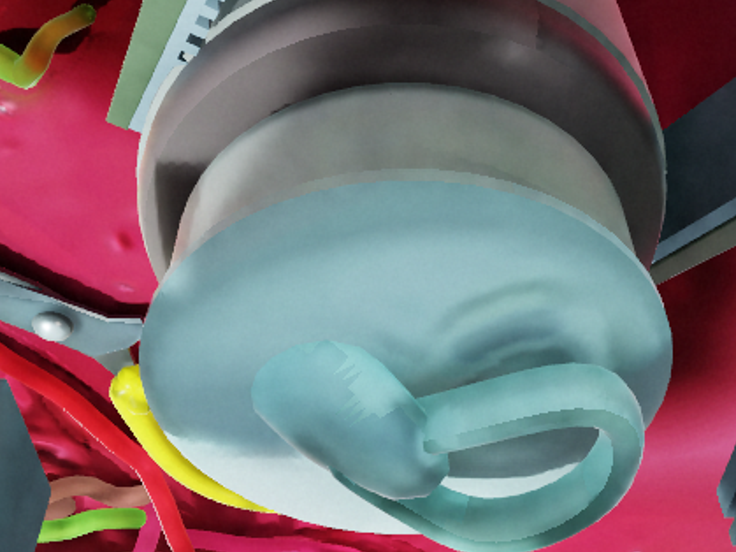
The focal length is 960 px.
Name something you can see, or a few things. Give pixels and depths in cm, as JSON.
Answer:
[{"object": "bright green strand", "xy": [55, 30], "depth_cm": 17.8}]

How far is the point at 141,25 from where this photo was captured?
0.126m

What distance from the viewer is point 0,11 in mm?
190

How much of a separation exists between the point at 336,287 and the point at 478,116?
0.087 ft

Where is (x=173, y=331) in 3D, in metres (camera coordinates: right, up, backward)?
(-0.023, -0.006, -0.113)

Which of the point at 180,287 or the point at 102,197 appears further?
the point at 102,197

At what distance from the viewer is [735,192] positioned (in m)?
0.138

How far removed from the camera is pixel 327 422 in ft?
0.374

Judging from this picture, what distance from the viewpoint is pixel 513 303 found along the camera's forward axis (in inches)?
4.21

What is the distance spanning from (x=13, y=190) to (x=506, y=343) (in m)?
0.149

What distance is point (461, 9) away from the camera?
4.62 inches

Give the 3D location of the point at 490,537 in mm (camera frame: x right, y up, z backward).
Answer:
(15, -32, -119)

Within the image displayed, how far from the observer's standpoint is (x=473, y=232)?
10.1 centimetres

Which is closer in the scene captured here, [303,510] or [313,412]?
[313,412]

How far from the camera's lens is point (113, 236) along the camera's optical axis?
0.754ft

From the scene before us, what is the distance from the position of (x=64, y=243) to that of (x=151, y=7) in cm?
12.1

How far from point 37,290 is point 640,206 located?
6.13 inches
